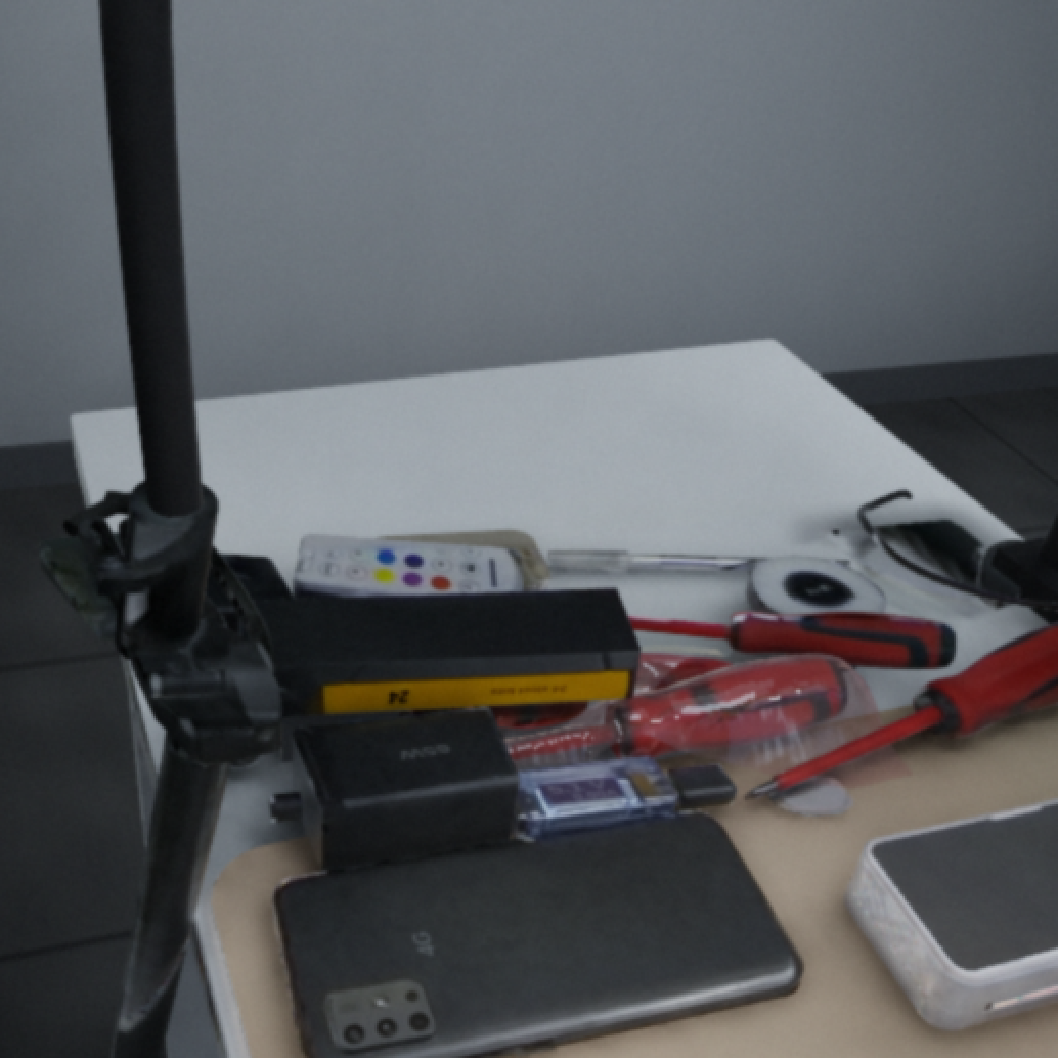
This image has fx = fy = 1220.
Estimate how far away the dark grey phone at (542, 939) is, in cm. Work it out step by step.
Real span ≈ 16.4 cm
Opposite edges: (288, 991), (765, 895)
Span in pixels = √((765 − 288)² + (991 − 895)²) = 487 px
Depth = focal length × real span / span in pixels = 1220 × 16.4 / 487 = 41.1 cm
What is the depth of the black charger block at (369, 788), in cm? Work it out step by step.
Real span ≈ 8.4 cm
Opposite edges: (270, 805), (513, 765)
Span in pixels = √((513 − 270)² + (805 − 765)²) = 246 px
Depth = focal length × real span / span in pixels = 1220 × 8.4 / 246 = 41.7 cm
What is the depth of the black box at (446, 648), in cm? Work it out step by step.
Real span ≈ 4.5 cm
Opposite edges: (444, 593), (449, 707)
Span in pixels = √((449 − 444)² + (707 − 593)²) = 114 px
Depth = focal length × real span / span in pixels = 1220 × 4.5 / 114 = 48.2 cm
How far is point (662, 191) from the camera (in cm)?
194.0
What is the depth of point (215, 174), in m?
1.72
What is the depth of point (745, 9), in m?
1.80
